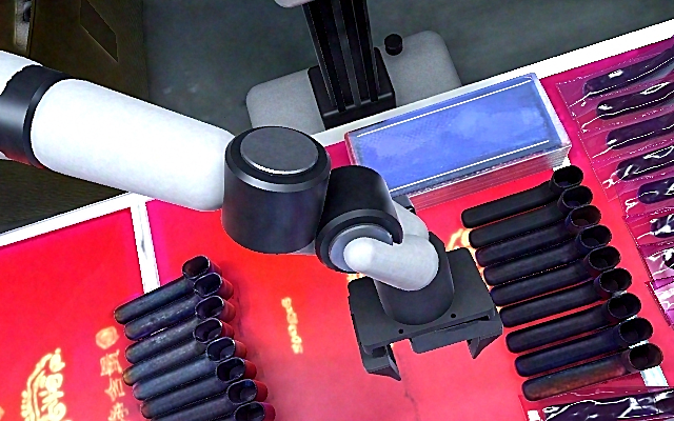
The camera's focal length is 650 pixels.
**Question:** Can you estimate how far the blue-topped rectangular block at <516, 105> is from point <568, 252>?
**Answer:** ~17.0 cm

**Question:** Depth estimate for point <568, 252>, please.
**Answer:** ~69.8 cm

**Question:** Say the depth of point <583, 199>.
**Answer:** ~71.3 cm

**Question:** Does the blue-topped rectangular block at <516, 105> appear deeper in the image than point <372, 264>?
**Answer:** yes

